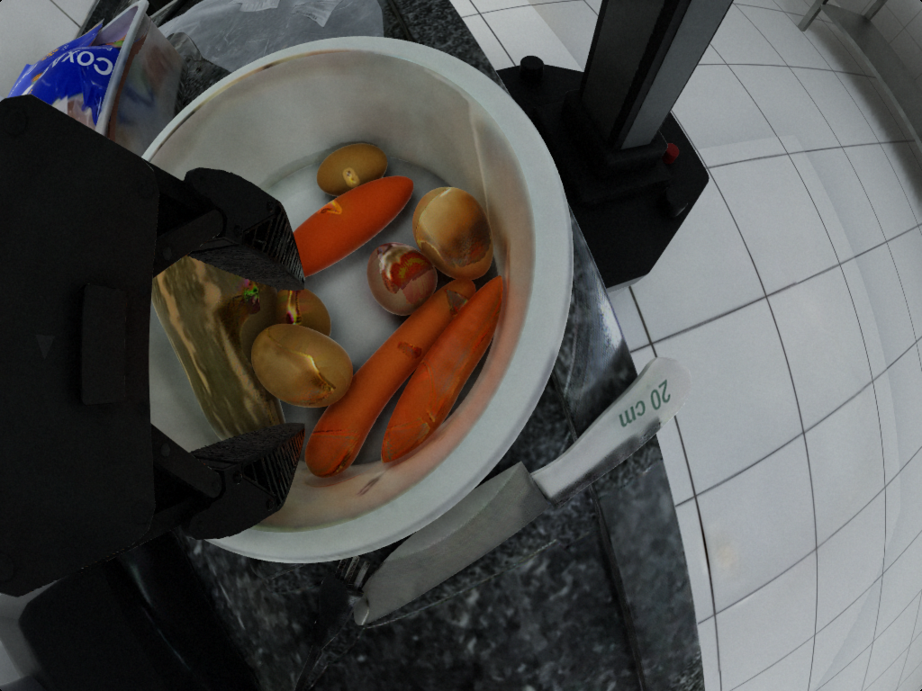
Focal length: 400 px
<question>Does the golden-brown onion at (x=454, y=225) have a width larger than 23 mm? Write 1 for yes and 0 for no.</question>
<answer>1</answer>
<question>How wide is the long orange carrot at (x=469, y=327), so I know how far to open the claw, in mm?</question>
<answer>26 mm</answer>
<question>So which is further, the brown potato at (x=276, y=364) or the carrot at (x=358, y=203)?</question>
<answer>the carrot</answer>
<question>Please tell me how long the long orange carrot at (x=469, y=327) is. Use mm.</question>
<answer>111 mm</answer>
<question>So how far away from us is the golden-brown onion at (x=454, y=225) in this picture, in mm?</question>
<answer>192 mm</answer>
